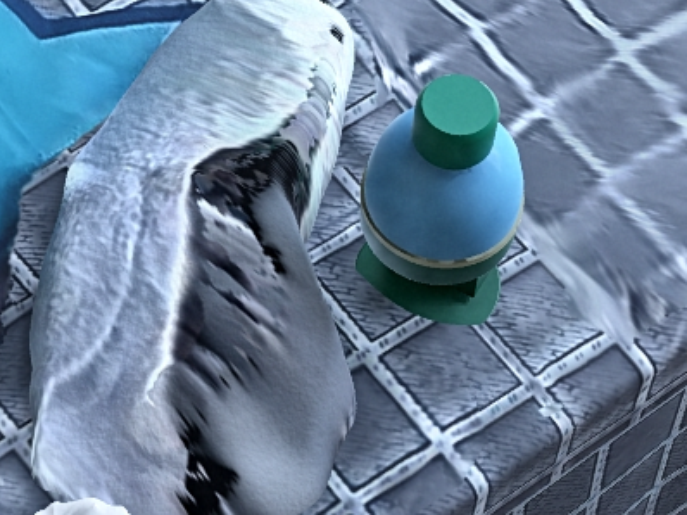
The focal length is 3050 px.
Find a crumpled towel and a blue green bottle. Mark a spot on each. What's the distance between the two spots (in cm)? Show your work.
Crumpled towel: pixel (216, 336), depth ≈ 105.0 cm
Blue green bottle: pixel (434, 227), depth ≈ 102.5 cm
Difference across the image ≈ 8.2 cm
Depth difference = 105.0 − 102.5 = 2.5 cm
Distance = √(difference across the image² + depth difference²) = √(8.2² + 2.5²) = 8.6 cm
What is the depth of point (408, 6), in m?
1.17
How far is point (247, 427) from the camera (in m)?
1.05
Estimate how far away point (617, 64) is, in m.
1.16
